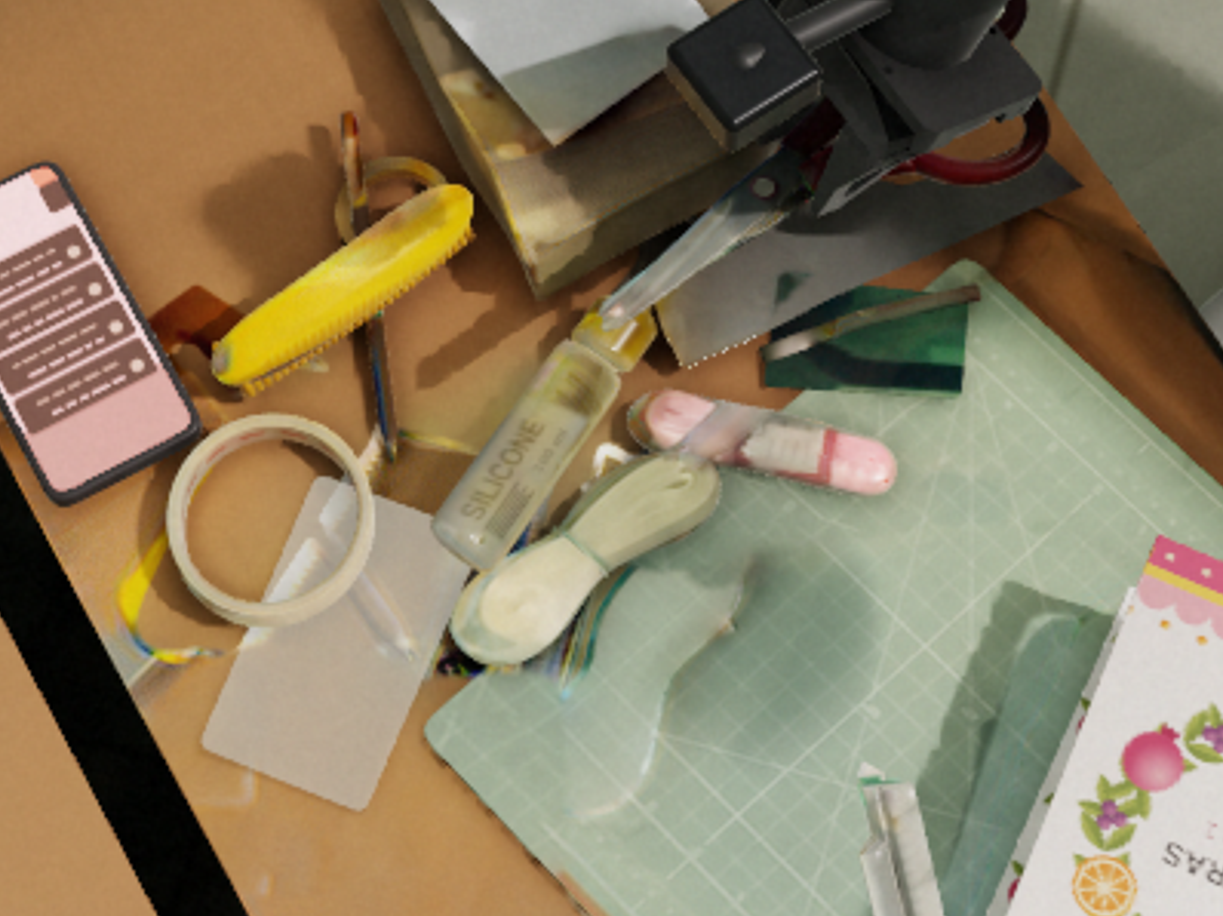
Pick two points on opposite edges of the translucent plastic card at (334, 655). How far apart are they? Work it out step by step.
True span ≈ 12.4 cm
Endpoints: (280, 780), (401, 504)
Apparent span = √((401 − 280)² + (780 − 504)²) = 301 px
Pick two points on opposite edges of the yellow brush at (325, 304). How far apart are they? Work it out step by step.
True span ≈ 12.8 cm
Endpoints: (219, 381), (473, 199)
Apparent span = √((473 − 219)² + (381 − 199)²) = 312 px
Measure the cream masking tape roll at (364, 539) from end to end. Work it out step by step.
True span ≈ 9.0 cm
Endpoints: (270, 414), (270, 627)
Apparent span = 627 − 414 = 213 px
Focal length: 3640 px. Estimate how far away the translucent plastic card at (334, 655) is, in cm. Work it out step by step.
Depth = focal length × true span / apparent span = 3640 × 12.4 / 301 = 150.0 cm
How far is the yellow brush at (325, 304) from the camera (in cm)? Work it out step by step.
Depth = focal length × true span / apparent span = 3640 × 12.8 / 312 = 149.3 cm
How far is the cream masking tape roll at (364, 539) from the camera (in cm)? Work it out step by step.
Depth = focal length × true span / apparent span = 3640 × 9.0 / 213 = 153.8 cm
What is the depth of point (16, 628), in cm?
222.9
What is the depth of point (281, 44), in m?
1.56
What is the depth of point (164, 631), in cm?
145.4
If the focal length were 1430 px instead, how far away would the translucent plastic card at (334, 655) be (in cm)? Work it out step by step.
Depth = focal length × true span / apparent span = 1430 × 12.4 / 301 = 58.9 cm
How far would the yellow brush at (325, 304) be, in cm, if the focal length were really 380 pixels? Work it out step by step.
Depth = focal length × true span / apparent span = 380 × 12.8 / 312 = 15.6 cm
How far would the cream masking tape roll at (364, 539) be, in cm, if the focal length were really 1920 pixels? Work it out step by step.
Depth = focal length × true span / apparent span = 1920 × 9.0 / 213 = 81.1 cm
